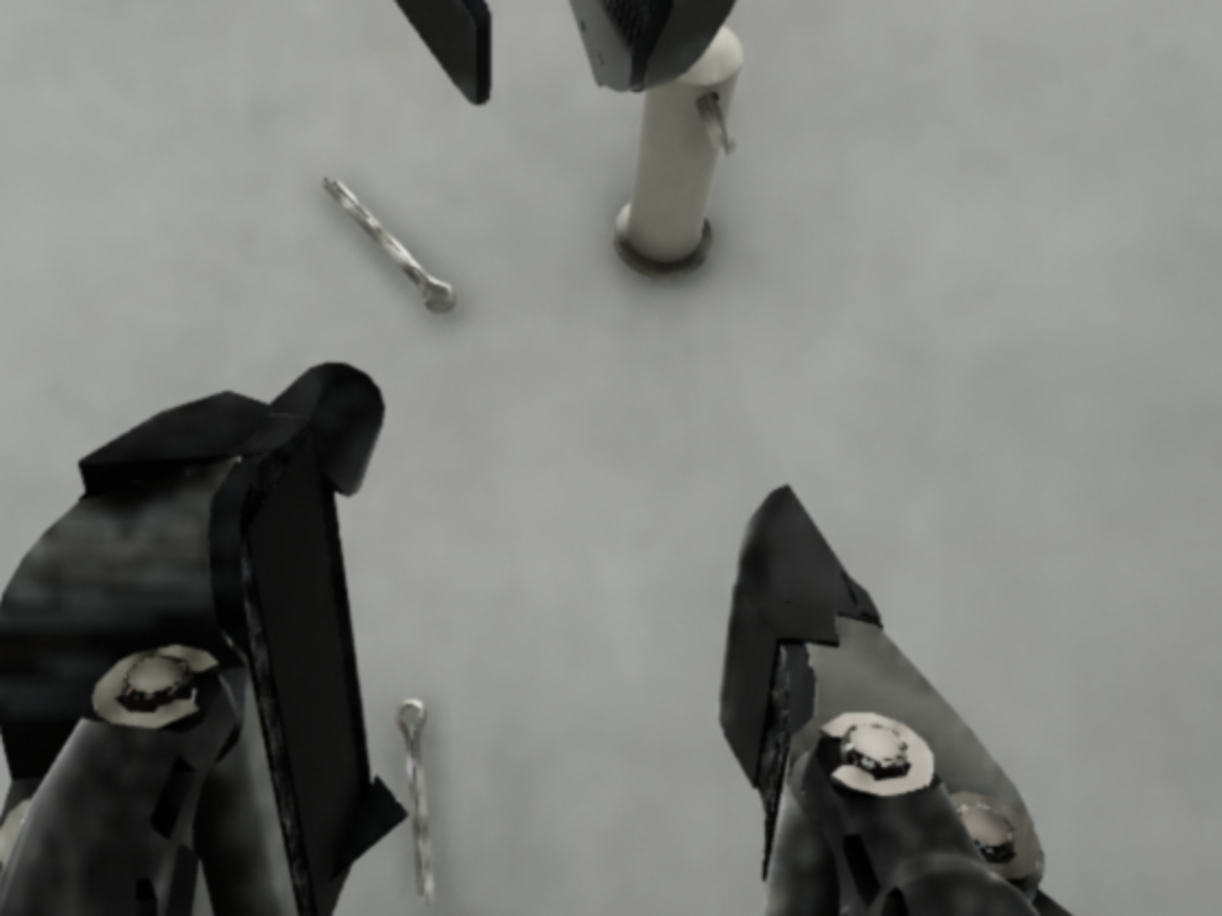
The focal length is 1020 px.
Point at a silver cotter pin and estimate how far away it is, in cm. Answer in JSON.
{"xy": [418, 851], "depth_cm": 20.8}
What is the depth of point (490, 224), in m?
0.278
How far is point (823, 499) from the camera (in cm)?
24.6
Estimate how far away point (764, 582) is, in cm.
11.1
